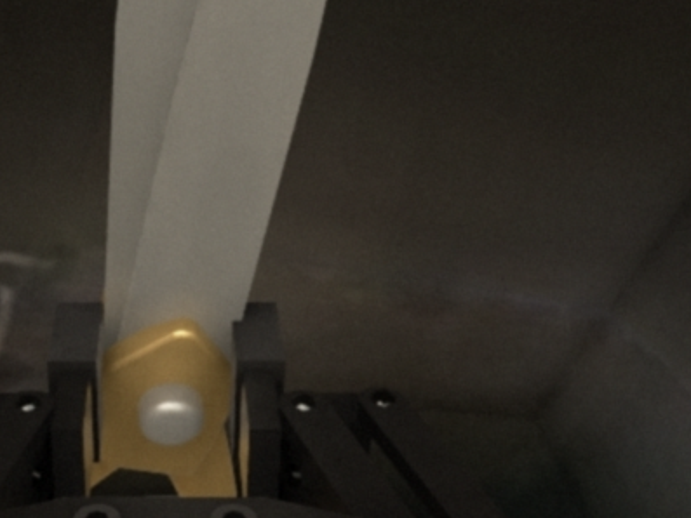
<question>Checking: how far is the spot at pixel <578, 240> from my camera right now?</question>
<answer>373 mm</answer>
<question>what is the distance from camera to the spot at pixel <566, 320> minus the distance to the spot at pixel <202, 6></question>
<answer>261 mm</answer>
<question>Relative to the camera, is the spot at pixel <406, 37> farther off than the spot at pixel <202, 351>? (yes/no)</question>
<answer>Yes</answer>
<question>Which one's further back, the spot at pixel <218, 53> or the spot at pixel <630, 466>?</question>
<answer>The spot at pixel <630, 466></answer>
